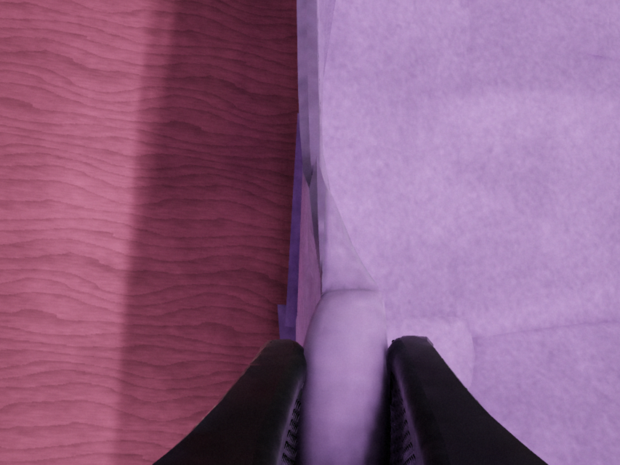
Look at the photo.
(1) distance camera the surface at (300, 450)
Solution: About 10.6 centimetres
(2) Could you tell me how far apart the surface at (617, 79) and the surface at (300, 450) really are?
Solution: About 32.3 centimetres
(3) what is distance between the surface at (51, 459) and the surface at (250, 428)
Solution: About 20.8 centimetres
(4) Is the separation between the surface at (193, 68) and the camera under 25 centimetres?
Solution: No
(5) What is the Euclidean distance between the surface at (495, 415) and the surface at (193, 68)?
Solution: About 18.3 centimetres
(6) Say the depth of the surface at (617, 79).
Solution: About 37.3 centimetres
